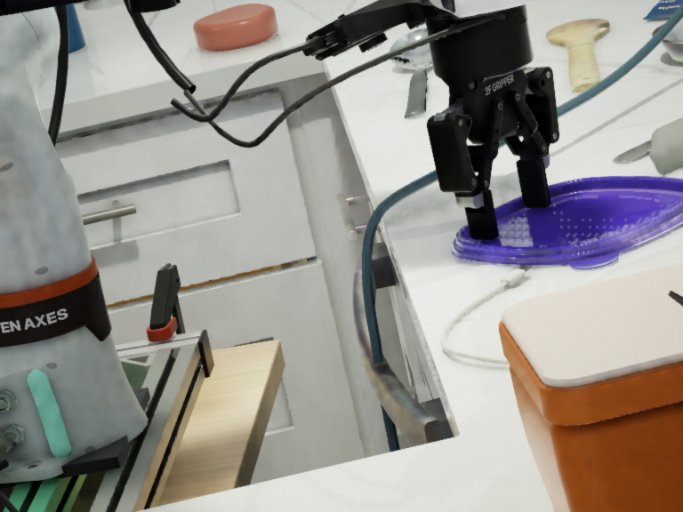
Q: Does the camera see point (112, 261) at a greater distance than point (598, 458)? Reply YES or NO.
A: YES
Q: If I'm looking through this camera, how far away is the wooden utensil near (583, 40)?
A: 2.62 meters
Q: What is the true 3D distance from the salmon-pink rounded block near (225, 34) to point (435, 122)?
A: 1.03 meters
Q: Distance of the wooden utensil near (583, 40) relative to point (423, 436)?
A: 0.76 meters
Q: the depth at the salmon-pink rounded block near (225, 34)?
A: 2.98 meters
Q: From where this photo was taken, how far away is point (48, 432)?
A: 2.23 meters
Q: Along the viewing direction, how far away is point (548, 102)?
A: 2.07 meters
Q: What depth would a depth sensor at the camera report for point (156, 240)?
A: 2.97 meters
